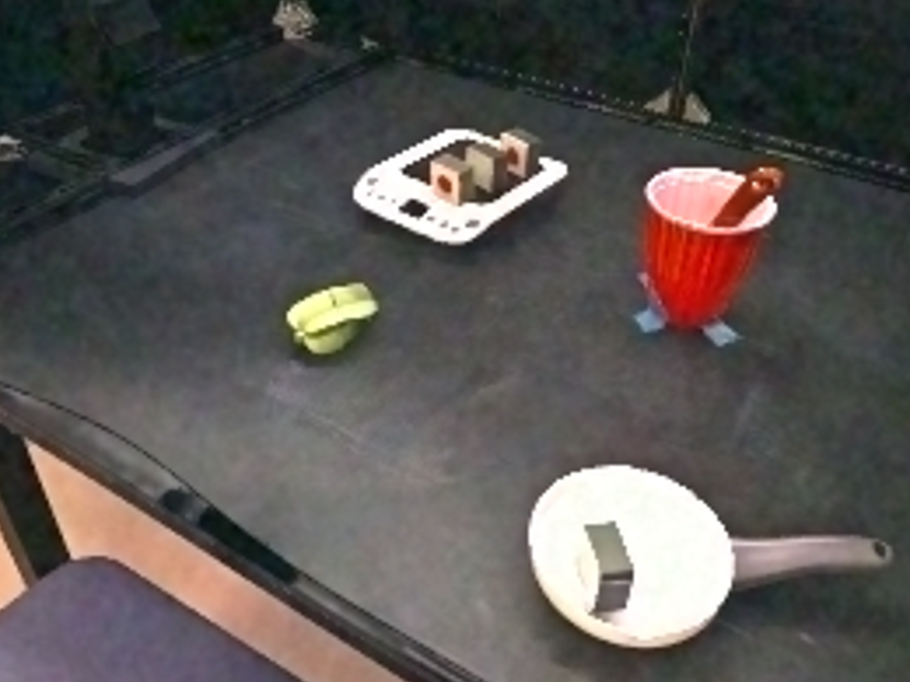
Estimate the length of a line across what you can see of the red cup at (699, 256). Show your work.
Real span ≈ 13.2 cm
Endpoints: (686, 328), (716, 172)
Span in the image = √((716 - 686)² + (328 - 172)²) = 159 px
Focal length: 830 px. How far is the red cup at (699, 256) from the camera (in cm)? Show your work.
Depth = focal length × real span / span in the image = 830 × 13.2 / 159 = 68.9 cm
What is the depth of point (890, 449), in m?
0.590
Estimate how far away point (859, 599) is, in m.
0.489
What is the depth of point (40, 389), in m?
0.607
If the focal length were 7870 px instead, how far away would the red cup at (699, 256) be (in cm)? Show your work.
Depth = focal length × real span / span in the image = 7870 × 13.2 / 159 = 653.4 cm
